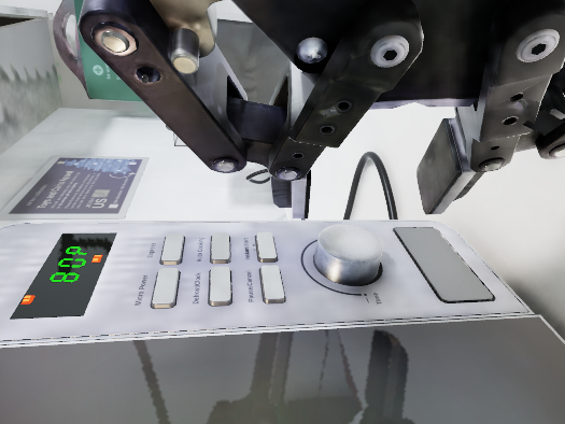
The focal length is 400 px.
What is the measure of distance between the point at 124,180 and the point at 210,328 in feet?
2.847

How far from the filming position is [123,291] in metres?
0.163

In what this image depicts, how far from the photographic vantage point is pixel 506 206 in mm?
200

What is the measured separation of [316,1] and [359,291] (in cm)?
13.1

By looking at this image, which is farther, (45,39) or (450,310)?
(45,39)

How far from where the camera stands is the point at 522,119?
3.55 inches

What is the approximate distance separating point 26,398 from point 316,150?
11.1 cm

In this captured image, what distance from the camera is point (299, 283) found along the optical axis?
17.5 cm

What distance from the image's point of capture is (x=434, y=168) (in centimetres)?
14.6

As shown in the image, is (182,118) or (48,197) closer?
(182,118)

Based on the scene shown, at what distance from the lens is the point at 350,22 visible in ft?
0.232

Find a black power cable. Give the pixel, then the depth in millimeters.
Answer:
(380, 167), 347 millimeters

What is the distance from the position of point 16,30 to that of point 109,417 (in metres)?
1.247

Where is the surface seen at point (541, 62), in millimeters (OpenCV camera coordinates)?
(47, -27, 70)

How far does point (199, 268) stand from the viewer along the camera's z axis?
0.587 feet

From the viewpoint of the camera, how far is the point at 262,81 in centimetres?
68.2

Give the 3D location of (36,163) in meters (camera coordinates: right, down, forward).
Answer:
(-0.597, -0.119, 0.987)
